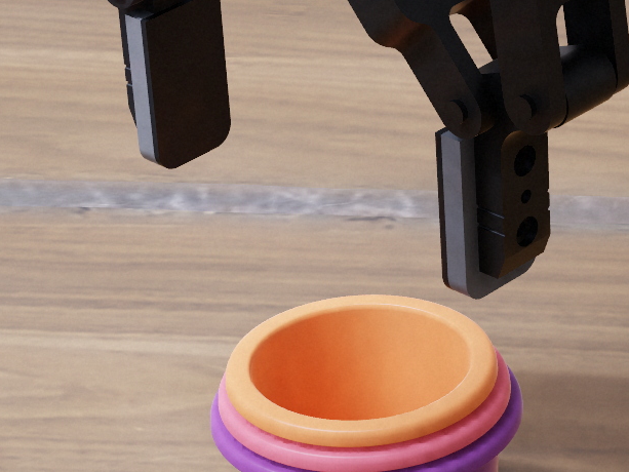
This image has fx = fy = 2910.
1. Tell me the distance between the point at <242, 18> and the orange cup seen at <384, 349>.
11.3 in
2. Need depth of the orange cup seen at <384, 349> from the camera.
25.9 in
3. The point at <60, 293> is how far from the camera?
30.6 in
4. What's the camera depth reading for the point at <268, 215>?
31.8 in
5. Which is the far one, the point at <404, 270> or the point at <242, 18>?
the point at <242, 18>
6. Measured from the camera, is the point at <628, 355> farther than the point at <472, 136>? (yes/no)
yes
